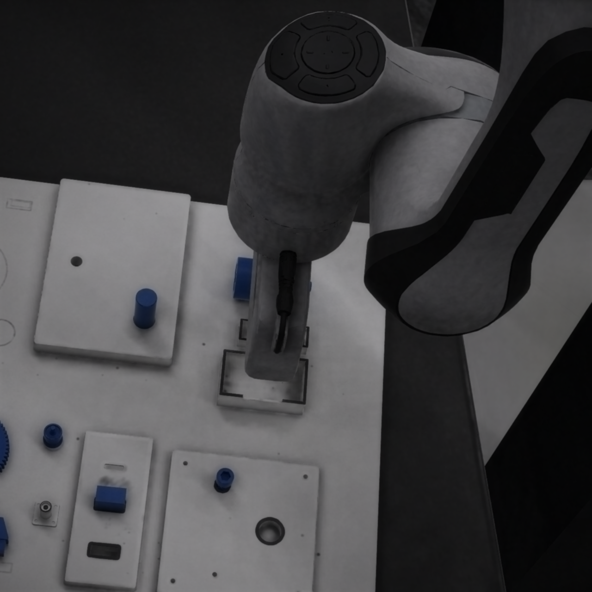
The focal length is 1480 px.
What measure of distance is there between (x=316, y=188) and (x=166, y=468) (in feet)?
0.940

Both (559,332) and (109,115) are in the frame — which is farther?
(559,332)

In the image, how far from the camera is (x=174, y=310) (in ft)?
3.785

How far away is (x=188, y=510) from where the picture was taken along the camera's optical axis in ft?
3.549

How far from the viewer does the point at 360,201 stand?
1250 millimetres

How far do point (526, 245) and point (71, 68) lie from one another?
22.06 inches

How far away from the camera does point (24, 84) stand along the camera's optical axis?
126.0 cm

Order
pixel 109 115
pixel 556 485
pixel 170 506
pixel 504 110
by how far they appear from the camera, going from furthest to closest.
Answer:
1. pixel 556 485
2. pixel 109 115
3. pixel 170 506
4. pixel 504 110

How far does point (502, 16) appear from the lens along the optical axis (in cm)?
149.8

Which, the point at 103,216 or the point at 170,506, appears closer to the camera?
the point at 170,506

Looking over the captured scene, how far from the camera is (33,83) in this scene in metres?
1.262

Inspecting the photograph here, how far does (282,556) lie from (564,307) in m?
0.857

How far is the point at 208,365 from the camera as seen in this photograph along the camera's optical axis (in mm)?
1150

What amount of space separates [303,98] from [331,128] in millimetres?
26

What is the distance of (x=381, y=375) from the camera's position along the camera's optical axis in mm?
1167

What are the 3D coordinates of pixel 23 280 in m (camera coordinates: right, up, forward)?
(-0.214, 0.012, 1.164)

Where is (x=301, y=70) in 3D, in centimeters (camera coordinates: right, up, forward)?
(0.3, 13.2, 87.1)
